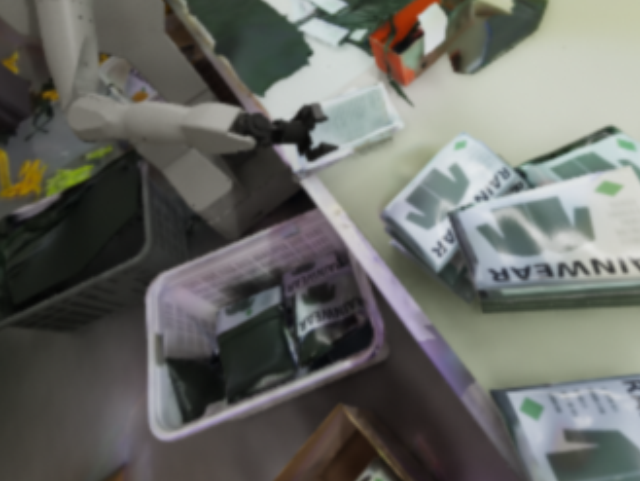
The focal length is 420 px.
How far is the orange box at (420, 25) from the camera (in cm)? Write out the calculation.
Actual size ≈ 18.3 cm
Edge pixels: (404, 6), (443, 53)
Size in pixels = √((443 - 404)² + (53 - 6)²) = 61 px
Distance = focal length × actual size / size in pixels = 420 × 18.3 / 61 = 126.0 cm
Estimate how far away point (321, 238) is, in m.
1.72
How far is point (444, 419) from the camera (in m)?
1.54
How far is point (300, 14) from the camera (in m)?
1.55
